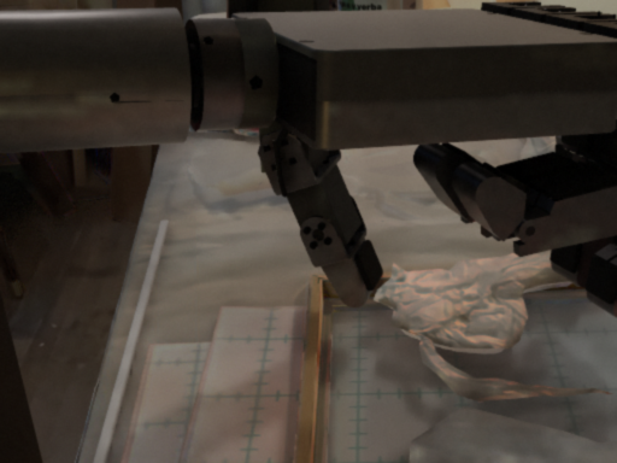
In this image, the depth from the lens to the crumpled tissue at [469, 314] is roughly 20 inches.
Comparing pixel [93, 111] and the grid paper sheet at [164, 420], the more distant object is the grid paper sheet at [164, 420].
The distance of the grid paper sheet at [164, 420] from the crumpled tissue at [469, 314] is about 6 inches.
